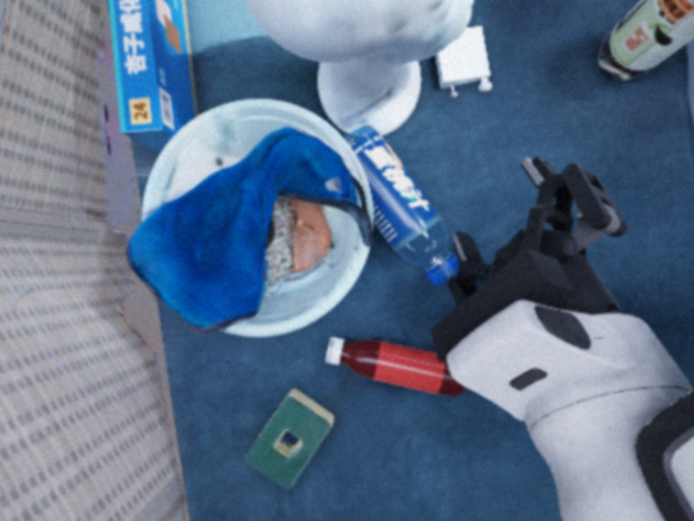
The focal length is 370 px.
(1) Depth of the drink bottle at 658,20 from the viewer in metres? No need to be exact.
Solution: 0.37 m
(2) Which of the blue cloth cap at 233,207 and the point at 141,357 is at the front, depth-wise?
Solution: the blue cloth cap at 233,207
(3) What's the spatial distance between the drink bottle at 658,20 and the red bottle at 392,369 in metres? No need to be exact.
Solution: 0.44 m
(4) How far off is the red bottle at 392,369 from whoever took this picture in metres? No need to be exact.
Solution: 0.43 m
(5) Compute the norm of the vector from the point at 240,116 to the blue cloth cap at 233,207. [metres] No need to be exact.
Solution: 0.10 m
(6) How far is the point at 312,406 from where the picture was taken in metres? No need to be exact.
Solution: 0.47 m
